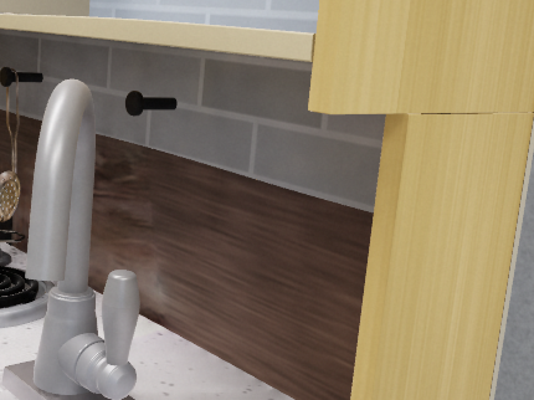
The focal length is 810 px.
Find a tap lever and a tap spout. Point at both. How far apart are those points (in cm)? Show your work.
Tap lever: pixel (122, 332), depth ≈ 45.6 cm
Tap spout: pixel (71, 153), depth ≈ 38.6 cm
Offset across the image ≈ 10.1 cm
Depth offset = 45.6 - 38.6 = 7.0 cm
Straight-line distance = √(offset across the image² + depth offset²) = √(10.1² + 7.0²) = 12.3 cm
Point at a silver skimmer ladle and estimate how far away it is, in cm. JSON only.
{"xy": [0, 200], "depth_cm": 73.9}
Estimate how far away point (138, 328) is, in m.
0.650
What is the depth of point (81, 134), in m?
0.467
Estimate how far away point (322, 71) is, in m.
0.309
